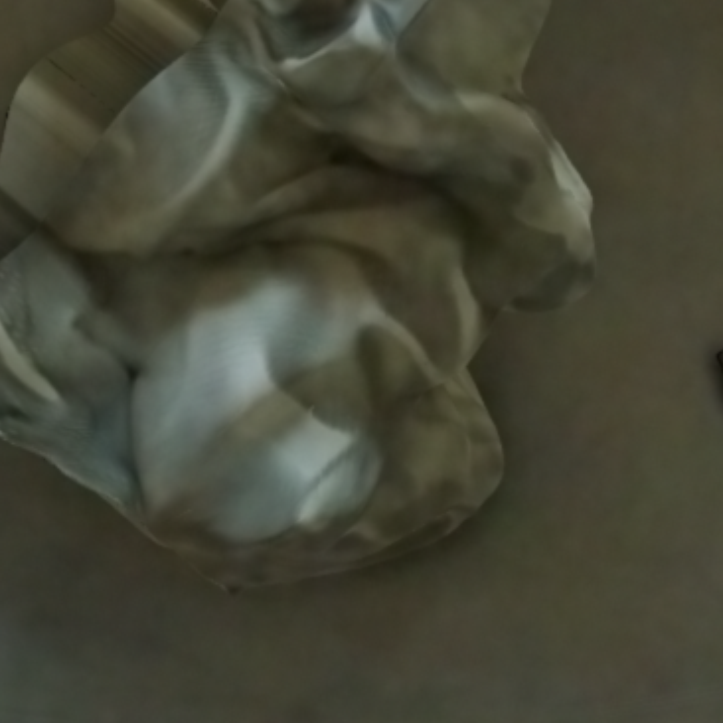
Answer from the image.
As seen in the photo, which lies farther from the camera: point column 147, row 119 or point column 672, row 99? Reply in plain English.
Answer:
It's point column 672, row 99.
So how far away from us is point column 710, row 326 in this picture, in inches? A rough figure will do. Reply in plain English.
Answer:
That's 11 inches.
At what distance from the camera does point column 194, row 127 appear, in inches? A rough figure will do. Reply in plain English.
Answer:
Maybe 6 inches.
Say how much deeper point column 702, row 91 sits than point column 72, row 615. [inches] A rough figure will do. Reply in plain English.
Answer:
Just about 2 inches.
